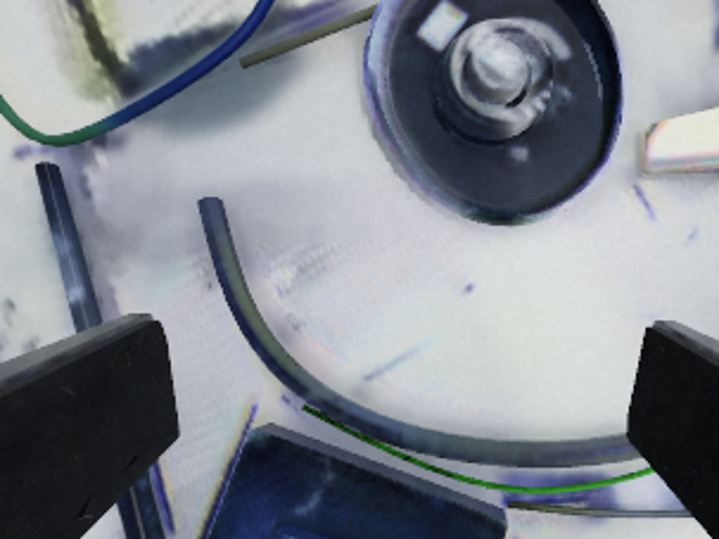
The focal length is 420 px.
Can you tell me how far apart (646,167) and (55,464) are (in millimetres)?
158

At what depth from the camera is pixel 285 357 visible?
0.470ft

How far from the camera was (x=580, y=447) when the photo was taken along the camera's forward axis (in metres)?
0.112

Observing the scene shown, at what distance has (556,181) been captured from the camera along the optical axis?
136 mm

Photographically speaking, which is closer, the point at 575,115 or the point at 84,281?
the point at 575,115

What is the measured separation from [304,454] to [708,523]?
10.7cm

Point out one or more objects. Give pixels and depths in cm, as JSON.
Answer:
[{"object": "dark grey cable", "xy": [278, 354], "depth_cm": 14.3}, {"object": "black oval speaker housing", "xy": [461, 98], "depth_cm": 14.1}, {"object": "thin dark rod", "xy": [77, 271], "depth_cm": 16.8}]

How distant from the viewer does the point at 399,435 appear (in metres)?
0.126

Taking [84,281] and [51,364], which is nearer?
[51,364]

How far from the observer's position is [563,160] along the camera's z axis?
136 millimetres

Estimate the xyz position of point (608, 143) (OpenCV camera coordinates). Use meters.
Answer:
(0.084, -0.041, 0.132)

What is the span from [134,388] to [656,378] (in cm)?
8.8

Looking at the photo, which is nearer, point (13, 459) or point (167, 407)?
point (13, 459)

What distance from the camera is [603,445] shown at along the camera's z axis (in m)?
0.110

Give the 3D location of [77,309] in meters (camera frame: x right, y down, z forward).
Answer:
(-0.092, 0.016, 0.164)

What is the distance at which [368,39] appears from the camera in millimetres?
154

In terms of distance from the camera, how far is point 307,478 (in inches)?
5.09

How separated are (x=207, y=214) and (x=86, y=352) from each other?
98mm
